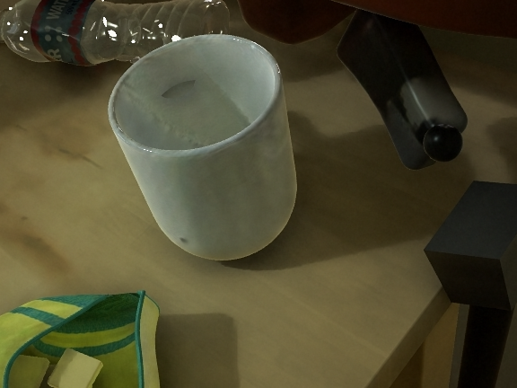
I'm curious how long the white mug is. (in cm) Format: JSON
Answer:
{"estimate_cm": 11.2}
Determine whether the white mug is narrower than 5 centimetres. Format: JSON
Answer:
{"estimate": false}
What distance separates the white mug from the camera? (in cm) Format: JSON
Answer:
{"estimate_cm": 35.7}
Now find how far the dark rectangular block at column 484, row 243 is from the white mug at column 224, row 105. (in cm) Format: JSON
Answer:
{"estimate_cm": 15.5}
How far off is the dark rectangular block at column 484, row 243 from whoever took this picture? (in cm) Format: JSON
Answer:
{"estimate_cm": 26.3}
